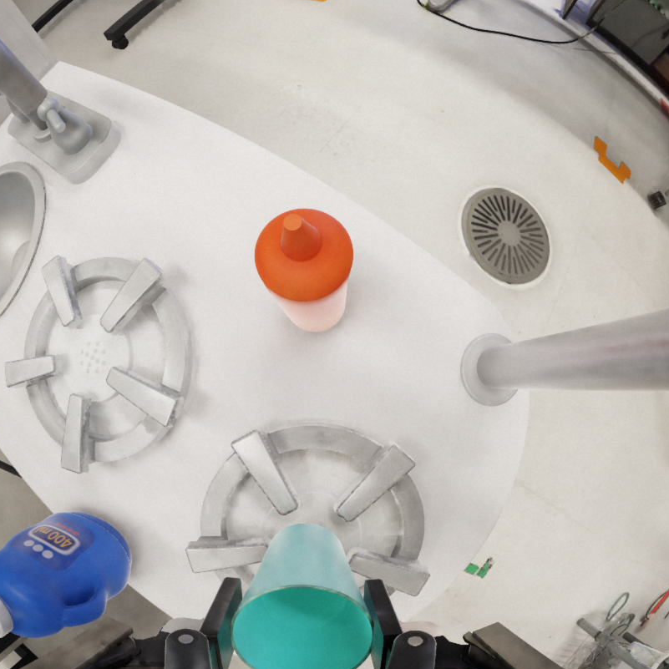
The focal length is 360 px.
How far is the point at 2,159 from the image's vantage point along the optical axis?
0.213 metres

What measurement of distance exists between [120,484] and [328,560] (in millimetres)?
153

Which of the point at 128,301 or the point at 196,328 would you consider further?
the point at 196,328

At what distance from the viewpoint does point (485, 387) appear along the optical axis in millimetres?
203

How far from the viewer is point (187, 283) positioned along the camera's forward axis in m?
0.206

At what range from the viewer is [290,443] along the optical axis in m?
0.186

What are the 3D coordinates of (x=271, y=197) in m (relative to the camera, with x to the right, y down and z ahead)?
(-0.039, -0.087, 0.215)

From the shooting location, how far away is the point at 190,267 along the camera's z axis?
207mm

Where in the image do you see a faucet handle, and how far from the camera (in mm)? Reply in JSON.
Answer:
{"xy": [67, 126], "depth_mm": 174}

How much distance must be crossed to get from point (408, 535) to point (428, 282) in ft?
0.494

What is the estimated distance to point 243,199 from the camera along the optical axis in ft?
0.702

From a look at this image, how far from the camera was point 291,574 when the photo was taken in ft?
0.324

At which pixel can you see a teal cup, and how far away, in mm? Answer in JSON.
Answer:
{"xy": [307, 575], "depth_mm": 98}

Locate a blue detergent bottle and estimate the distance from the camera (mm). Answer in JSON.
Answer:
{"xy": [73, 565], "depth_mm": 127}

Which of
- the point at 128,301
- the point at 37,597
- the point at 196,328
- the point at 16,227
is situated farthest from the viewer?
the point at 16,227

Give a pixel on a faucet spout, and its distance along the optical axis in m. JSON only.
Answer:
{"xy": [22, 96], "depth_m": 0.110}

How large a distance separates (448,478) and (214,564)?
0.145 metres

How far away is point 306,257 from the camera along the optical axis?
0.111 meters

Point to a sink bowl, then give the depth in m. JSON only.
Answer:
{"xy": [16, 205], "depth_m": 0.244}

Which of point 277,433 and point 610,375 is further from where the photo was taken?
point 277,433

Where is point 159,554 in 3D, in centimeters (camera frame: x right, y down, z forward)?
(-11.2, 14.3, 18.3)

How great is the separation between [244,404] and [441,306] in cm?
13.0
